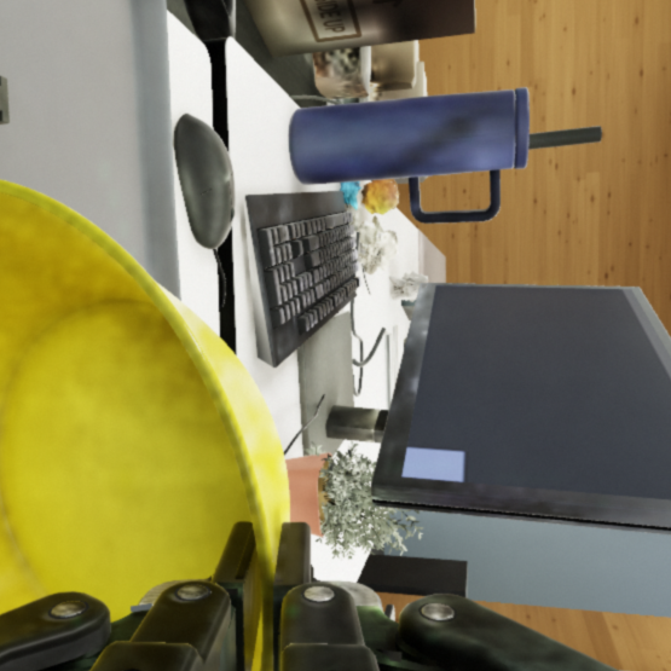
<question>Is the black computer mouse at pixel [207, 157] further back in the scene than the potted plant at pixel [318, 484]?</question>
<answer>No.</answer>
<question>What's the distance to point [347, 217] from the camera position? Tell me briefly.</question>
<answer>It's about 1.010 metres away.</answer>
<question>How far does the camera sit from point [537, 666]? Tell me briefly.</question>
<answer>Its depth is about 0.085 metres.</answer>
<question>For the orange-yellow lumpy ball at pixel [386, 200] and the black keyboard at pixel [300, 235], whose distance to the camera is larger? Tell me briefly.</question>
<answer>I think the orange-yellow lumpy ball.</answer>
